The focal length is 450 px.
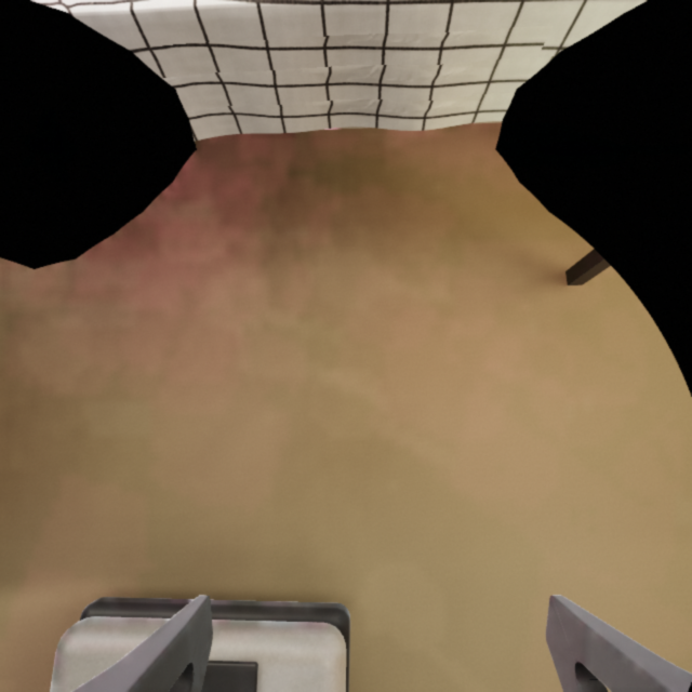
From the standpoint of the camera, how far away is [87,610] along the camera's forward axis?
0.802 meters

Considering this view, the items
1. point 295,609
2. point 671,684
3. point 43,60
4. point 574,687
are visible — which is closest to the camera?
point 43,60

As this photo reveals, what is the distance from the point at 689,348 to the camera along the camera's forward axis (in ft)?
0.048

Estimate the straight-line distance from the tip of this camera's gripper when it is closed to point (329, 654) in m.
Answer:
0.723

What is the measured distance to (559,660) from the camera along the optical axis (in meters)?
0.112

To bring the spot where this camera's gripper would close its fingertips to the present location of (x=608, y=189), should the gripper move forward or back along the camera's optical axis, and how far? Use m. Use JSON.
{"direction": "back", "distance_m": 0.103}

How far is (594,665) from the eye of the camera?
0.097 metres

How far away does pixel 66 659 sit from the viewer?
70.4 cm

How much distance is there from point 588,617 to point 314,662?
748mm

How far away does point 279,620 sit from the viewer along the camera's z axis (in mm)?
793

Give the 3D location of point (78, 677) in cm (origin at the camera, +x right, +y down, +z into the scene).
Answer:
(-41.8, 51.7, 69.8)

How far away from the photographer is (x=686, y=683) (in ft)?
0.255

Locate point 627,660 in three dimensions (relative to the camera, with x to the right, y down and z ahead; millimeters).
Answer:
(54, 60, 86)

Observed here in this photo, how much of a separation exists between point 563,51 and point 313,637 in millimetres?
860

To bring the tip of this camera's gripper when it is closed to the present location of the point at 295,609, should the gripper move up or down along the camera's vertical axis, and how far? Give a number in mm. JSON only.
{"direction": "down", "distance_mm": 405}

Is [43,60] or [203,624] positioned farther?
[203,624]

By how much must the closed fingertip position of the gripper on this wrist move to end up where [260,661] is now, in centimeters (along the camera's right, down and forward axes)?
(-14.4, 42.4, 58.4)

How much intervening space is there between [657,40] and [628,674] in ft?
0.366

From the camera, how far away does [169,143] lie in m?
0.016

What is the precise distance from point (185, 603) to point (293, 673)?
247 millimetres

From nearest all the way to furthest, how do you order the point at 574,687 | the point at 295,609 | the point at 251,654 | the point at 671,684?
the point at 671,684 → the point at 574,687 → the point at 251,654 → the point at 295,609

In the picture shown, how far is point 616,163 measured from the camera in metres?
0.016

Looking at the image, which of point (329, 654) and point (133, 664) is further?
point (329, 654)

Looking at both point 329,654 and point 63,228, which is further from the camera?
point 329,654

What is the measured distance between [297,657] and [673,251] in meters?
0.853

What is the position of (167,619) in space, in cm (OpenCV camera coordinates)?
(-30.7, 46.8, 76.7)
